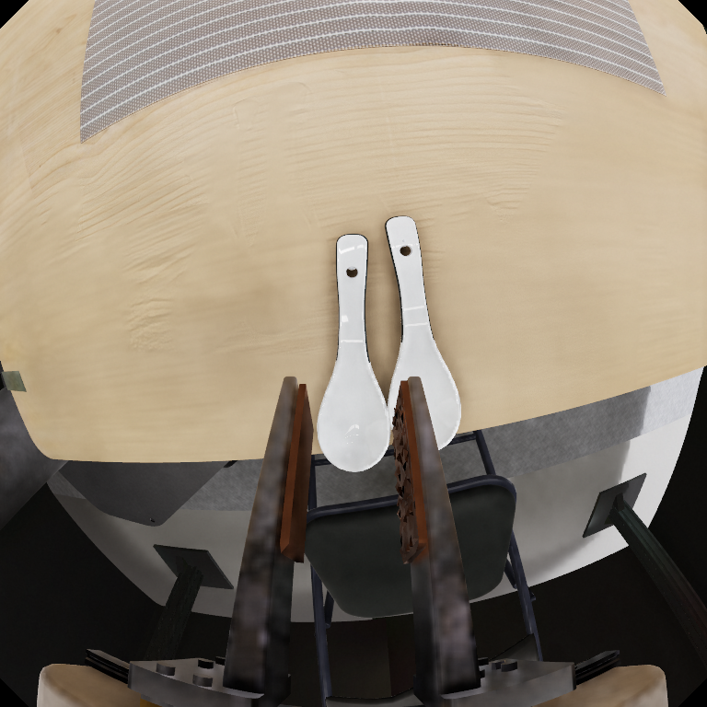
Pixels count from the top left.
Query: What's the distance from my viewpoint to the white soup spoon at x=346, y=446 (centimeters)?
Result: 20 cm
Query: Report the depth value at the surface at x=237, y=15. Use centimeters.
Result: 12 cm
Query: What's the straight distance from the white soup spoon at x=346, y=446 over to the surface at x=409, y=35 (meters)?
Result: 0.26 m
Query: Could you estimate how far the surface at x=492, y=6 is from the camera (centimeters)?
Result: 11 cm
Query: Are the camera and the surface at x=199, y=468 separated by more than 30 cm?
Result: yes
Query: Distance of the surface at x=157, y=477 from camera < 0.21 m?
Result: no
